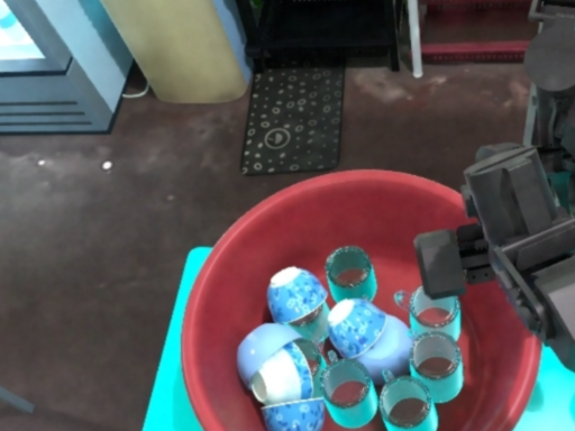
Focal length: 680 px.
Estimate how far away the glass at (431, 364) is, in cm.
80.0
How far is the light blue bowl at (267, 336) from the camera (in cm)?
85.5
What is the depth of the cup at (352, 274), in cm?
91.1
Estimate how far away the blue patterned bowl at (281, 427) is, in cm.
82.1
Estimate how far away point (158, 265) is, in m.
1.873
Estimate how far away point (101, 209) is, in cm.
200.6
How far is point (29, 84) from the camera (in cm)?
197.1
